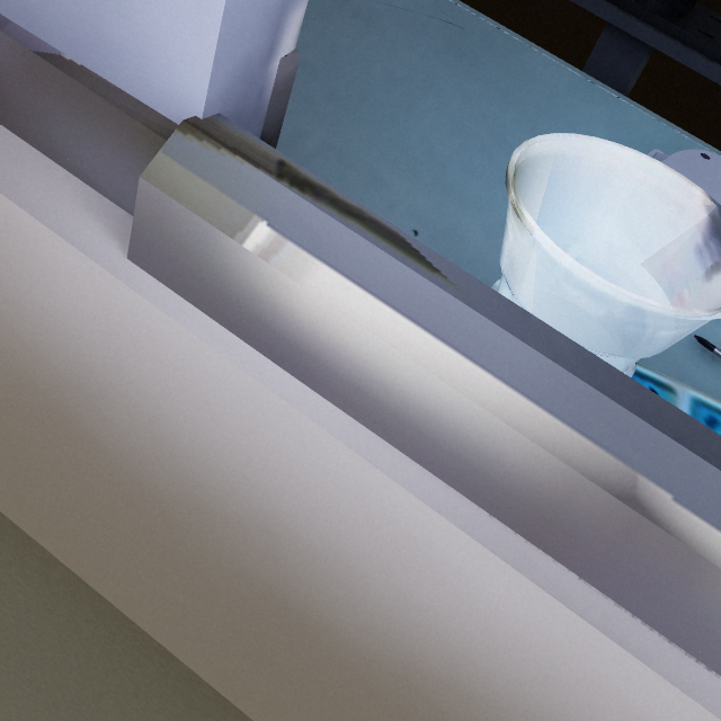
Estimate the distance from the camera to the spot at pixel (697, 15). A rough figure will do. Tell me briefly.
Looks like 79 cm.
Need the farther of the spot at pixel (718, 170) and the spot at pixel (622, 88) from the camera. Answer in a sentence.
My answer is the spot at pixel (622, 88).
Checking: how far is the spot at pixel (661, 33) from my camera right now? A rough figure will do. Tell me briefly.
About 76 cm.
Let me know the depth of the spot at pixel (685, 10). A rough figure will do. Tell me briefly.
Roughly 77 cm.
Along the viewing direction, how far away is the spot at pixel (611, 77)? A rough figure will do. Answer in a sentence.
That's 82 cm.
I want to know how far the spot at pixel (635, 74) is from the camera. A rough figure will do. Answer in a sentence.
It's 82 cm away.
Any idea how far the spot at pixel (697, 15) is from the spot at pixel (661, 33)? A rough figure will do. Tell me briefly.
Somewhere around 5 cm.
